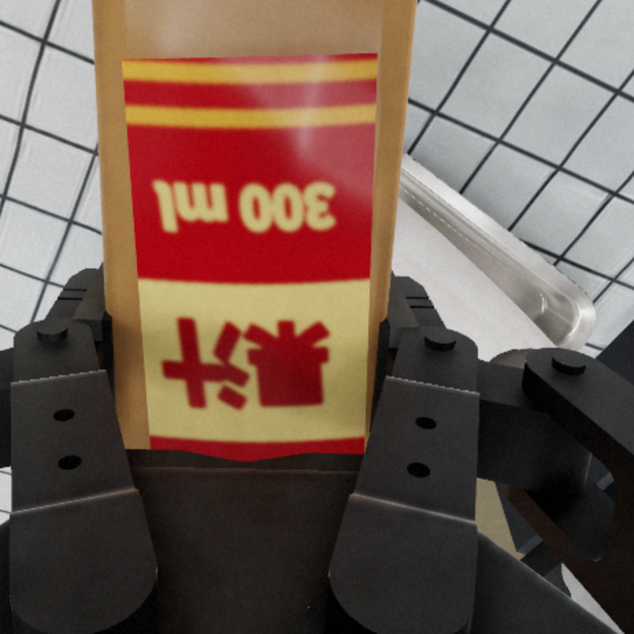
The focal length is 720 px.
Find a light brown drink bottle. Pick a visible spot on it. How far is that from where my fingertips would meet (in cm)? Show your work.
Where the fingertips would meet: pixel (246, 300), depth ≈ 15.5 cm
Light brown drink bottle: pixel (270, 256), depth ≈ 11.5 cm
Forward = object depth − fingertip depth = 11.5 − 15.5 = -4.0 cm
Right of the fingertips ≈ 0.4 cm
Down from the fingertips ≈ -1.1 cm
Total distance = √(forward² + right² + down²) = √((-4.0)² + 0.4² + (-1.1)²) = 4.2 cm
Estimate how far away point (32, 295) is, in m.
0.433
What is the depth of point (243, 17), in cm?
10.4
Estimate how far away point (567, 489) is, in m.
0.109
